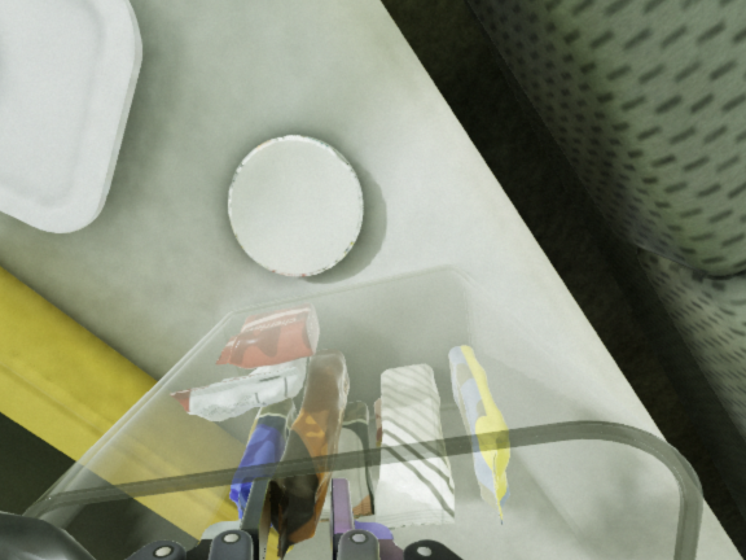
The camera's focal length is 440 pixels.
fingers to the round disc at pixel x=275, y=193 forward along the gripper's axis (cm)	4.8
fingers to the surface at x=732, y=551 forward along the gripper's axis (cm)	9.4
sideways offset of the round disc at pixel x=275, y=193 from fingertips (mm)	13 to the left
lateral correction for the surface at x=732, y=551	right
